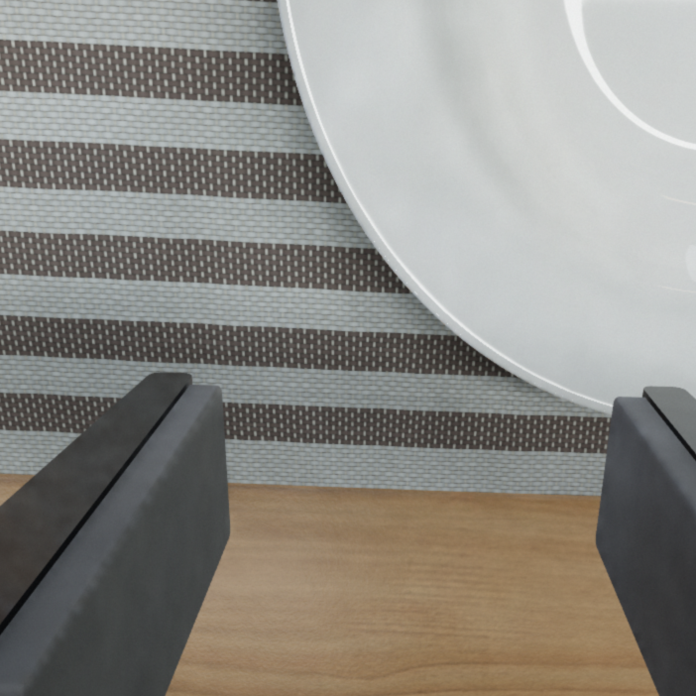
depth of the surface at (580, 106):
205 mm
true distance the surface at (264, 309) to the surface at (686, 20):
126 mm
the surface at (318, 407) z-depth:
240 mm
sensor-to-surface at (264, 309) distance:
232 mm
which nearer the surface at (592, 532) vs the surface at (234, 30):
the surface at (234, 30)
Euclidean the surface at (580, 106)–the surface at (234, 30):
85 mm
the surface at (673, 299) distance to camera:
198 mm
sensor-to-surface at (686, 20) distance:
200 mm
